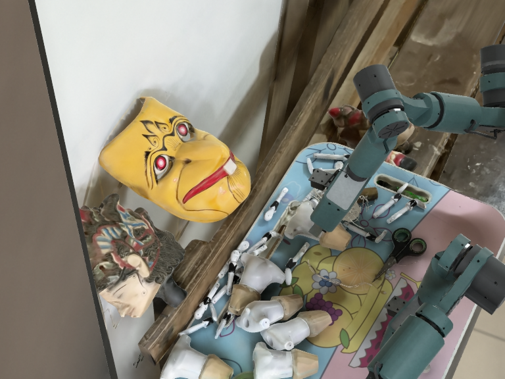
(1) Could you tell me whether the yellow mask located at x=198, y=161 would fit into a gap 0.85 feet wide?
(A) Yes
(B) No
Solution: (A)
